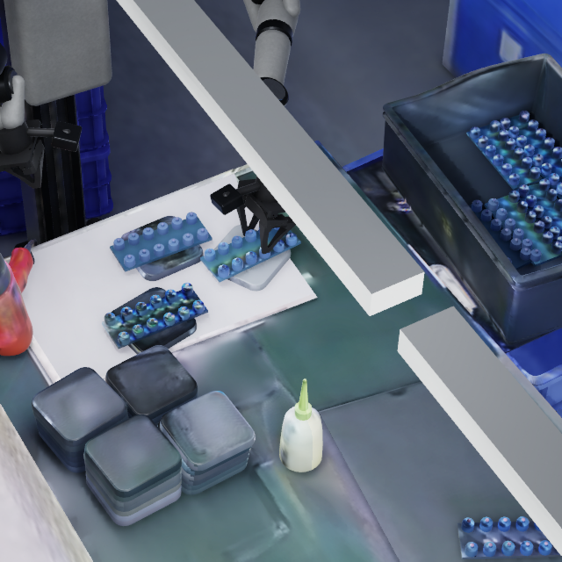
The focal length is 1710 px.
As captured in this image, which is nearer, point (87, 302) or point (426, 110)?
point (87, 302)

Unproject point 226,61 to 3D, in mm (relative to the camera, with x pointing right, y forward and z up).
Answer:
(-59, 1847, 236)

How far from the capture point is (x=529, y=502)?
58.57 inches

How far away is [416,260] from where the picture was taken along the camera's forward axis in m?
3.000

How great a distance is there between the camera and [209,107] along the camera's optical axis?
1.825 m

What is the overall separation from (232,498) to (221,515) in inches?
1.38

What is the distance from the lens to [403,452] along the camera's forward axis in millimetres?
2711

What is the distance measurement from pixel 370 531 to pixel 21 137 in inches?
32.60

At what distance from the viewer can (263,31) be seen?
2968mm

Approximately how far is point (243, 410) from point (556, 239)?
2.223ft

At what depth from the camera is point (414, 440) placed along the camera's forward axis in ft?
8.949

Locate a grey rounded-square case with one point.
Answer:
(116, 460)

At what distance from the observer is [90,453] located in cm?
258.7

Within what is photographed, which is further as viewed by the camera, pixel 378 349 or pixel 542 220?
pixel 542 220

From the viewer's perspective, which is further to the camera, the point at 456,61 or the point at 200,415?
the point at 456,61

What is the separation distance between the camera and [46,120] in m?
3.298

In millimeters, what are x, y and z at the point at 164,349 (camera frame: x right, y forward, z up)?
(-189, 2779, -112)

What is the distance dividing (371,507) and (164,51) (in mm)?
1001

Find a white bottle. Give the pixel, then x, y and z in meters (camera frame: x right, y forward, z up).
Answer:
(295, 456), at (0.022, 2.656, -0.272)
